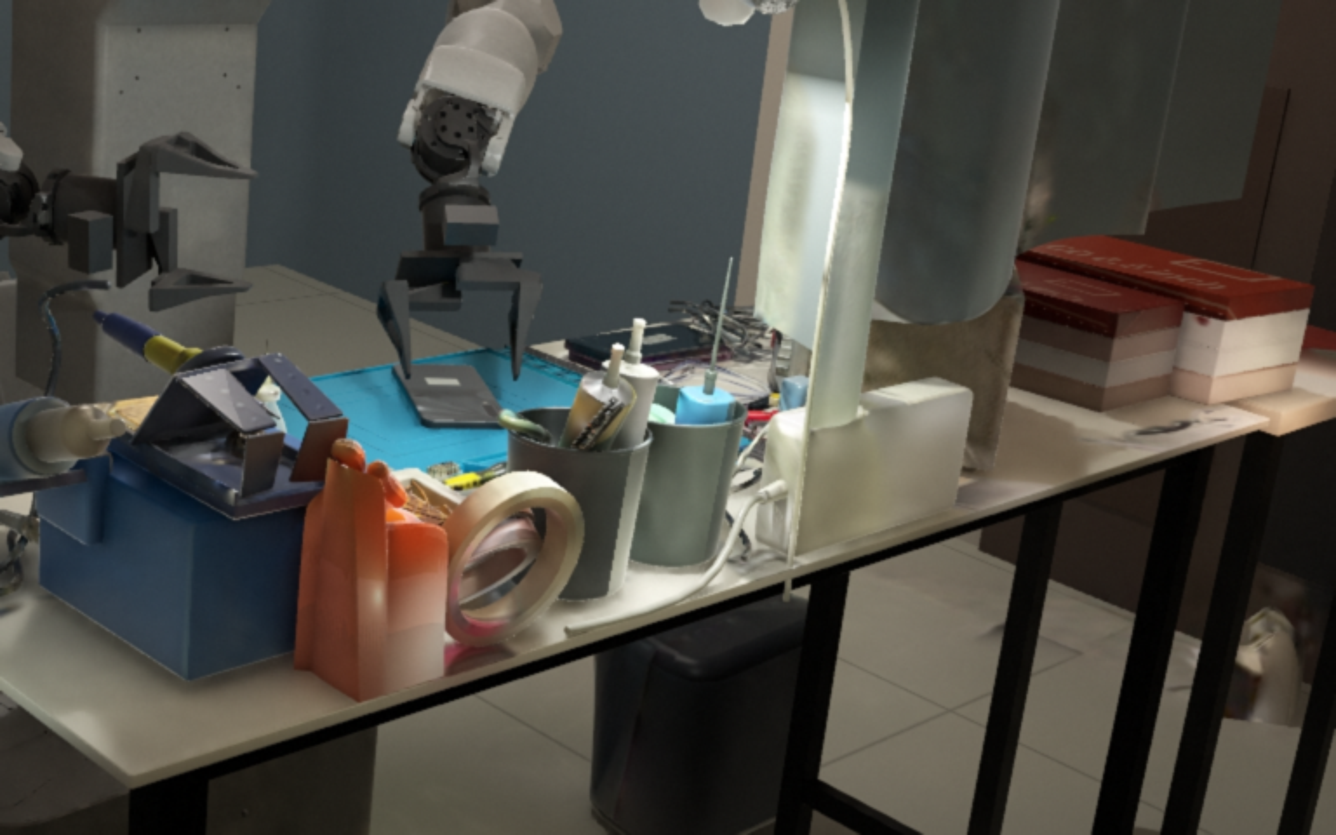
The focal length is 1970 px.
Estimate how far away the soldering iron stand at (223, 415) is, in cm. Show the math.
Real size ≈ 8.9 cm
Edges: (180, 490), (257, 356)
Size in pixels = sqrt((257 - 180)^2 + (490 - 356)^2) = 155 px
Distance from the camera = focal length * real size / size in pixels = 1970 * 8.9 / 155 = 113.1 cm
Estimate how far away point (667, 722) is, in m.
2.35
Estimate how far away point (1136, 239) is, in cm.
326.8
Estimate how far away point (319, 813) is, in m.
2.19
